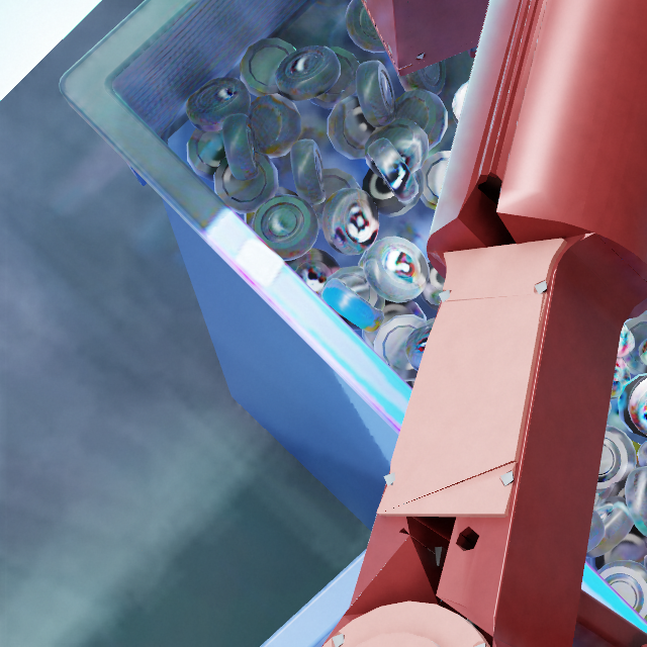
Operator: Which is nearer in depth, the spot at (x=560, y=386) or the loose wheel located at (x=385, y=265)? Tell me briefly.
Robot: Looks like the spot at (x=560, y=386).
Operator: Which is nearer in depth, the spot at (x=256, y=212) or the spot at (x=643, y=142)? Tell me briefly.
Robot: Looks like the spot at (x=643, y=142).
Operator: Which is nearer in depth, the spot at (x=376, y=391) or the spot at (x=565, y=1)? Tell me briefly.
Robot: Looks like the spot at (x=565, y=1).
Operator: I'm checking: the spot at (x=412, y=469) further than 0.75 m from the camera?
Robot: no
